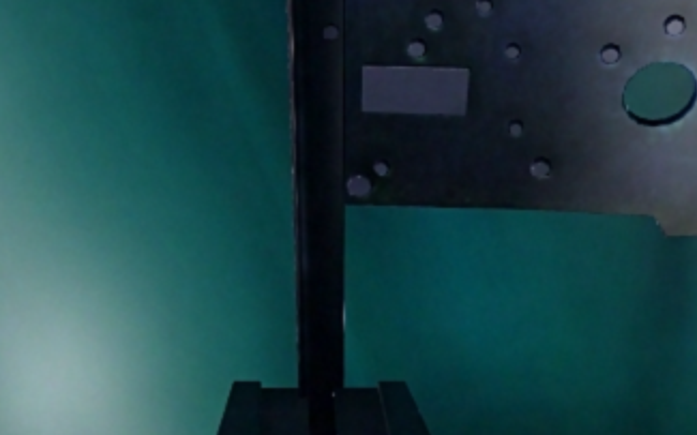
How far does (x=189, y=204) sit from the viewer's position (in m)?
0.240

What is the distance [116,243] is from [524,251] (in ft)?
0.305

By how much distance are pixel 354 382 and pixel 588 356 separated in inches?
2.20

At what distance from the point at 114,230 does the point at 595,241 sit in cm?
10.7

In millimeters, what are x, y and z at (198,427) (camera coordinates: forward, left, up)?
(281, 40, -56)

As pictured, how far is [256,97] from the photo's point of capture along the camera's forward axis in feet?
0.730

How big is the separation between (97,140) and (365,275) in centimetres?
6.7

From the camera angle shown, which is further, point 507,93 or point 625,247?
point 625,247

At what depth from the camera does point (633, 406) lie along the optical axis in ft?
0.835

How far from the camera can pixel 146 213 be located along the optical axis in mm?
243

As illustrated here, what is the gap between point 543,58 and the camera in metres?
0.141

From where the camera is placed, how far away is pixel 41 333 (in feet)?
0.884

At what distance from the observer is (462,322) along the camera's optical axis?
0.813ft

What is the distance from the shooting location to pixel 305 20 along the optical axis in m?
0.138

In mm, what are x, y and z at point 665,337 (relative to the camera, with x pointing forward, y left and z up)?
(242, -70, -27)

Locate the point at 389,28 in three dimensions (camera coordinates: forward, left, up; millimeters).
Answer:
(140, -5, 24)

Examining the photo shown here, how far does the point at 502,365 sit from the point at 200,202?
8.0cm

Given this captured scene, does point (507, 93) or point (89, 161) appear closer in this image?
point (507, 93)

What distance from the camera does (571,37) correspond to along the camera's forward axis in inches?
5.46
